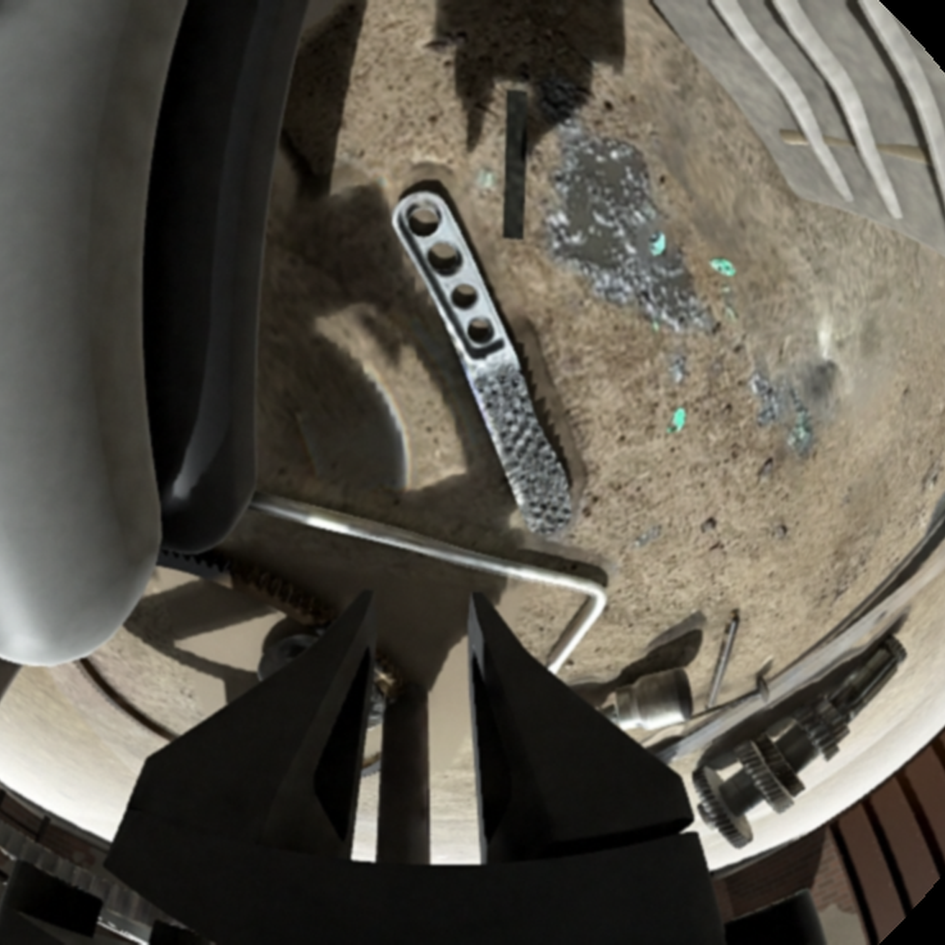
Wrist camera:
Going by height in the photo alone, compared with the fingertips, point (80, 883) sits lower.
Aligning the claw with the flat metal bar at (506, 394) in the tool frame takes 4.1 cm right and 1.2 cm up.
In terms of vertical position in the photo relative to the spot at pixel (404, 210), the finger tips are further down.
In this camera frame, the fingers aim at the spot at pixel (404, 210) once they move up.
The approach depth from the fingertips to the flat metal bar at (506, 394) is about 14.9 cm.
